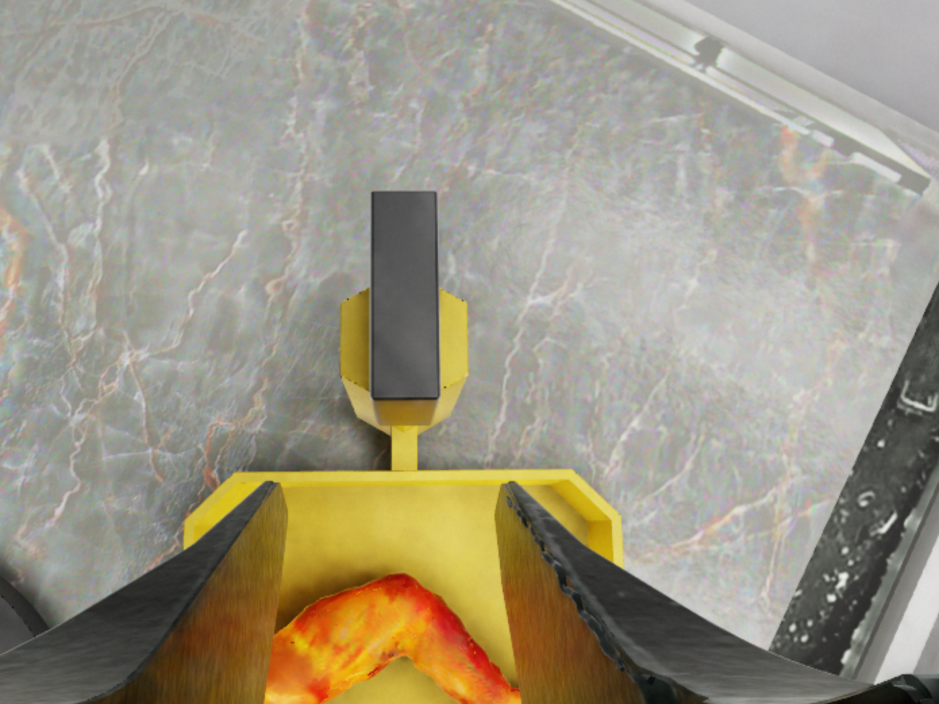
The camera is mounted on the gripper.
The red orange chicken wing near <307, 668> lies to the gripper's left.
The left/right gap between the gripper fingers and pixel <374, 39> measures 0.006 meters left.
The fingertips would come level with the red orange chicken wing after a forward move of 0.009 meters.
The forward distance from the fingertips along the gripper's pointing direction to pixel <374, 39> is 0.212 meters.
